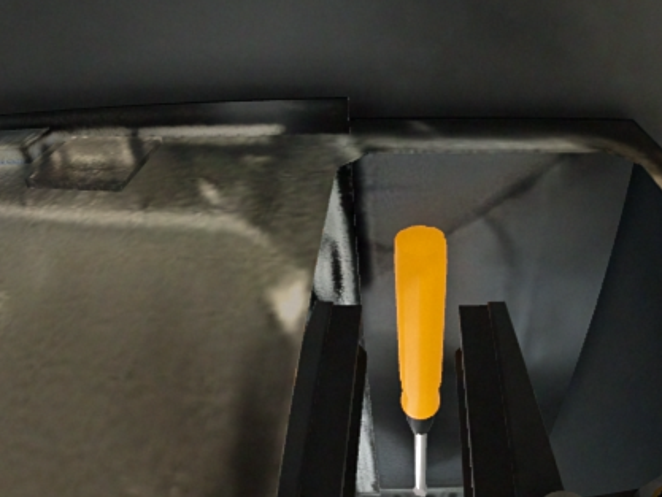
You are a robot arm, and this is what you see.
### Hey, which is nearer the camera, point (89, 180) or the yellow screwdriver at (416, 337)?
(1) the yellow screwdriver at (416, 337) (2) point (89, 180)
2

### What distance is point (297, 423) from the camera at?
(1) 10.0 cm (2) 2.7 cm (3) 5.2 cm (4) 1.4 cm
1

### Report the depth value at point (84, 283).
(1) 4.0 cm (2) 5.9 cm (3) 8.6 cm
3

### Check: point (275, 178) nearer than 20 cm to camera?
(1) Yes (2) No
1

